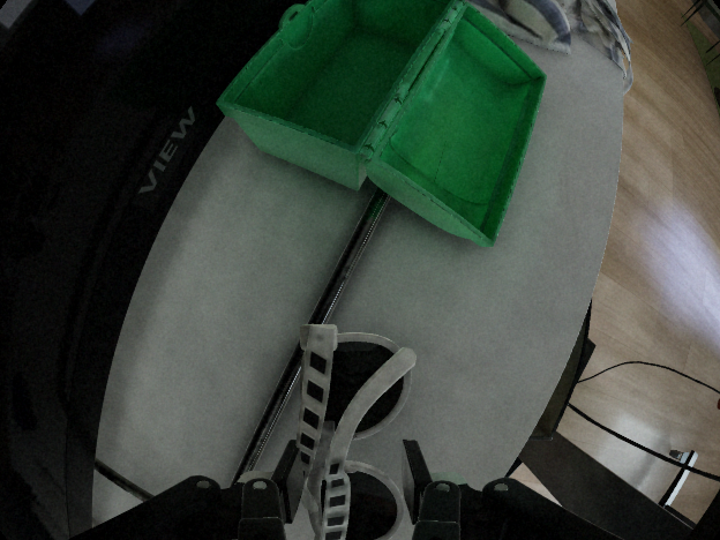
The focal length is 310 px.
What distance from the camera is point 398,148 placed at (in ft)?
0.51

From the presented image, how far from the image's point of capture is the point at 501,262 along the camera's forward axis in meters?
0.17

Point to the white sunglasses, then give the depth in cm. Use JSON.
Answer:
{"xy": [352, 394], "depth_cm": 12.4}

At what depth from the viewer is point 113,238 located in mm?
111

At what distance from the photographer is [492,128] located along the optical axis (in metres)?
0.17

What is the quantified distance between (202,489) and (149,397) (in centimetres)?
14.2

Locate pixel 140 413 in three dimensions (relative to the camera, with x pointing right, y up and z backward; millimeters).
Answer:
(-161, -106, -167)

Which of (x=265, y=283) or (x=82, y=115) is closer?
(x=82, y=115)

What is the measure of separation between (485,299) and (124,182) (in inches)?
7.83

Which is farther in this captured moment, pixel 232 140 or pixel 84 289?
pixel 232 140

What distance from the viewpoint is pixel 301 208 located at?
178mm

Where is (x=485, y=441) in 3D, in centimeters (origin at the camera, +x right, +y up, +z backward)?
(7.9, -10.8, -16.1)

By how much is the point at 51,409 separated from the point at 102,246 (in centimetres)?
9.6

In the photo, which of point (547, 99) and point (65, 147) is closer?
point (65, 147)

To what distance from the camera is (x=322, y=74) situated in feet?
0.60

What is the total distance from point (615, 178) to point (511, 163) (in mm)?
119

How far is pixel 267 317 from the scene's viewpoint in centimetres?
17.2

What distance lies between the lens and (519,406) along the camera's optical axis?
0.16 m
